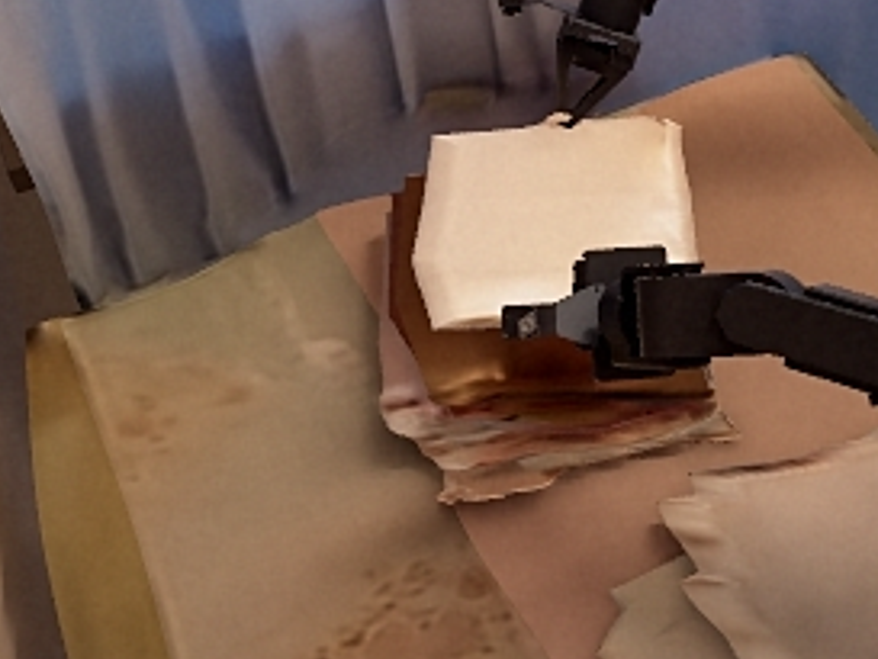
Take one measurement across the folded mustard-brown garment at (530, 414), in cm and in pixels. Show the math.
Physical span ≈ 18.8 cm
Opposite edges: (450, 414), (661, 414)
Apparent span = 661 - 450 = 211 px
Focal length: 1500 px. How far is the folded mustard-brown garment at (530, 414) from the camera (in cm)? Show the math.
Distance from the camera = focal length × physical span / apparent span = 1500 × 18.8 / 211 = 133.6 cm
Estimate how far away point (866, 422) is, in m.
1.333
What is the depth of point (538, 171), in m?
1.390
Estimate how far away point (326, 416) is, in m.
1.459
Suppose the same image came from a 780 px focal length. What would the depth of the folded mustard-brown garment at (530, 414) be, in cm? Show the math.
Distance from the camera = focal length × physical span / apparent span = 780 × 18.8 / 211 = 69.5 cm
